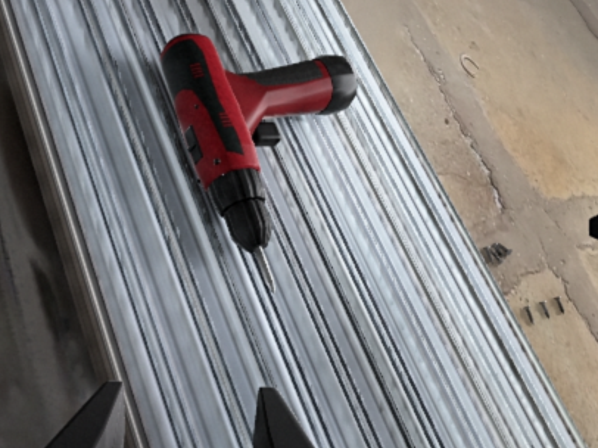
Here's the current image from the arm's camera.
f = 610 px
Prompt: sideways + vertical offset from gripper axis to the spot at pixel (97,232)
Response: 0.078 meters to the left / 0.110 meters down.

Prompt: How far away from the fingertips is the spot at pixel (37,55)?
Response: Around 0.377 meters.

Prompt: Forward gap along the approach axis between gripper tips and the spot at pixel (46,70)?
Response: Around 0.346 meters.

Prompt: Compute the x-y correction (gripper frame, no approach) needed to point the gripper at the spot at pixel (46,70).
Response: 0.123 meters to the left / 0.028 meters down.

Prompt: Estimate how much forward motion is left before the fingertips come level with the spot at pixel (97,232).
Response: Around 0.259 meters.

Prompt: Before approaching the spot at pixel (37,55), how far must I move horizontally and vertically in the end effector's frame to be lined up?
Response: 0.130 meters to the left / 0.019 meters down.

